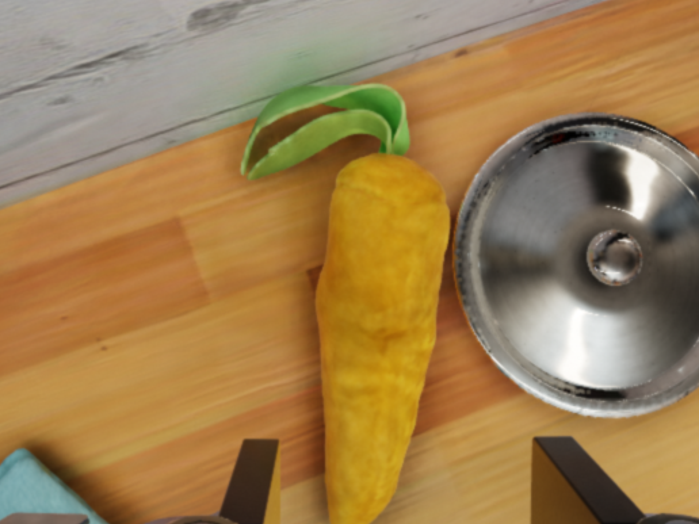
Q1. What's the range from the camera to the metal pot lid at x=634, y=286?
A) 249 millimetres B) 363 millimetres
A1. A

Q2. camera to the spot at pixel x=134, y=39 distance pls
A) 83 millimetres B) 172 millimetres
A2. B

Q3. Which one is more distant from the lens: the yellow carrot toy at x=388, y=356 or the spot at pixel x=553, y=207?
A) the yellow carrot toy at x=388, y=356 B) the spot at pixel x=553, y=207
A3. B

